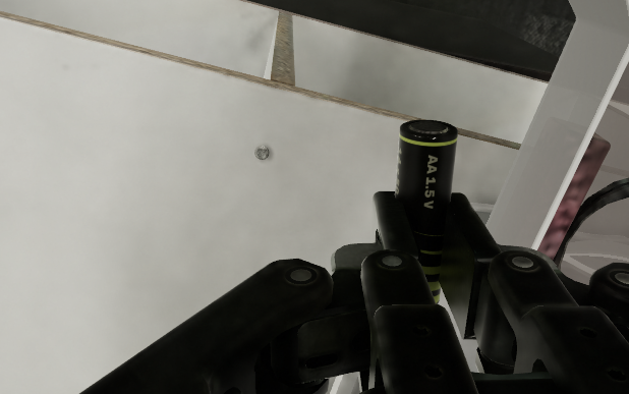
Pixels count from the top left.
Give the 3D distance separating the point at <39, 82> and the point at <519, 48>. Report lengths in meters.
Approximately 0.646 meters
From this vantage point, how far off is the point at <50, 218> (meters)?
Approximately 0.316 meters
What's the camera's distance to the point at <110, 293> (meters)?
Approximately 0.334 meters
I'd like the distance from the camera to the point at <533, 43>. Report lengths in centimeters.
Approximately 112.8 centimeters
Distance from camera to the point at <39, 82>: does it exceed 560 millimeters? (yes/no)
No
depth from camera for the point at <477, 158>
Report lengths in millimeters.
Approximately 311 millimeters
